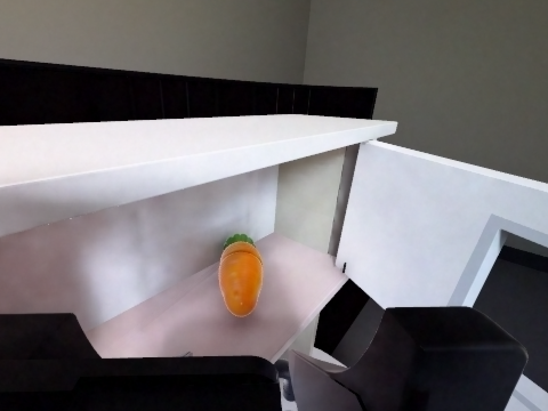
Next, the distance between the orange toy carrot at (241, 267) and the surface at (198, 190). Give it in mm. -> 73 millimeters.
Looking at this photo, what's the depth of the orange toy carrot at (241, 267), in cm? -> 18.9 centimeters.
